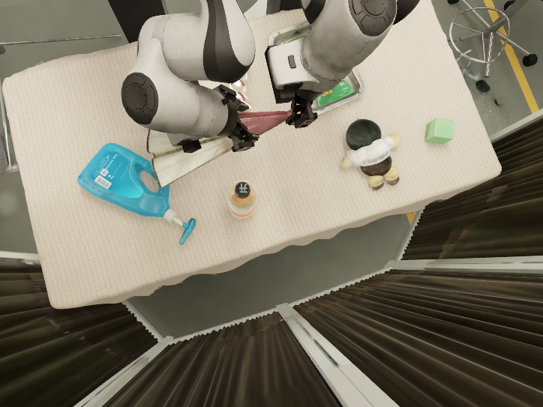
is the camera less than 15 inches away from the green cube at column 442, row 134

No.

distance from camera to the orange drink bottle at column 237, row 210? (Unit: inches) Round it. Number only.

32

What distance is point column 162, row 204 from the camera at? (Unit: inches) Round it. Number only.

35

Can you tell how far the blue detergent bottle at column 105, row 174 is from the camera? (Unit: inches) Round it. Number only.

34

